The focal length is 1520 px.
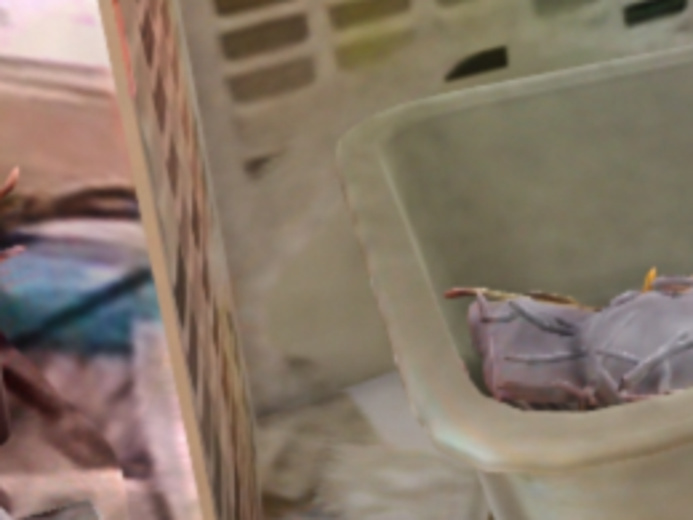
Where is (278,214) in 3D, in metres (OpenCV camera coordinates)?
(-0.023, -0.016, 0.536)

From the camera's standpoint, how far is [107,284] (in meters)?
0.605

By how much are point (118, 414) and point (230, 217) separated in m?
0.095

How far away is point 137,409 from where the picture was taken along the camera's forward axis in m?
0.575

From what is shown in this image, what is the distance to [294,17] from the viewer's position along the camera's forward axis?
0.519 meters

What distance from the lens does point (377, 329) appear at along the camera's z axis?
1.859 feet

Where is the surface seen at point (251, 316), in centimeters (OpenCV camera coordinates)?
(-3.3, 2.0, 54.2)

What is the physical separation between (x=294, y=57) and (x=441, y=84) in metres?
0.059

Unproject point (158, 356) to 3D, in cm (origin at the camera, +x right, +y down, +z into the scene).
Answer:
(-7.4, 3.8, 61.7)

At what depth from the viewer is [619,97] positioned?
1.449 feet

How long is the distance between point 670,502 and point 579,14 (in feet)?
1.059

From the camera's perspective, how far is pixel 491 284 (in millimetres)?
446

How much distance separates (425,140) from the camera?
0.435 m

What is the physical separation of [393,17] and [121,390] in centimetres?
17.8

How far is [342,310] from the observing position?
558mm

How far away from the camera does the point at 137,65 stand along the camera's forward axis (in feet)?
0.995
